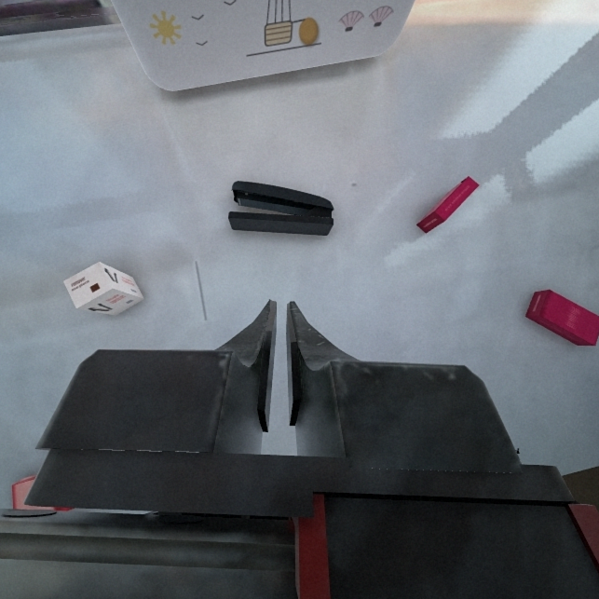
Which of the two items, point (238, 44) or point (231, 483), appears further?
point (238, 44)

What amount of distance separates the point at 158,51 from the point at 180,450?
408mm

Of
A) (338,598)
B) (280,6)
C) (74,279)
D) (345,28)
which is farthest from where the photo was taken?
(345,28)

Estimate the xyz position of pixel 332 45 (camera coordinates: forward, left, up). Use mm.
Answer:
(314, -38, 333)

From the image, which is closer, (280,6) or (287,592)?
(287,592)

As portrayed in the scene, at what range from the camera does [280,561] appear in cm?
2.8

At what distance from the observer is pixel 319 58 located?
324mm

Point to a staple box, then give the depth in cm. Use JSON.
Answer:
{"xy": [583, 332], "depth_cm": 31.5}

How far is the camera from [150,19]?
0.745ft

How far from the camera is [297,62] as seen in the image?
32.0cm

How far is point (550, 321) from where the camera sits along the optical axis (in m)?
0.313

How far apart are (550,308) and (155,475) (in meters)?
0.415

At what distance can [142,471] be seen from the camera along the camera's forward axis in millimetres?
25

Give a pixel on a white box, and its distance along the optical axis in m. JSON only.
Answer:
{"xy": [97, 289], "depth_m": 0.211}

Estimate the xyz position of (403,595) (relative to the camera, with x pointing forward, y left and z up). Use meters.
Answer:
(0.024, -0.009, -0.027)

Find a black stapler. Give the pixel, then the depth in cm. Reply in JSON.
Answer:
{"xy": [305, 218], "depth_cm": 27.5}

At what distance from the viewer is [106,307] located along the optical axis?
0.774 ft

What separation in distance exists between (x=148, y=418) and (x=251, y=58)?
421 millimetres

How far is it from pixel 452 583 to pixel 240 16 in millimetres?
415

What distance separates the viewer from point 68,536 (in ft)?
0.086
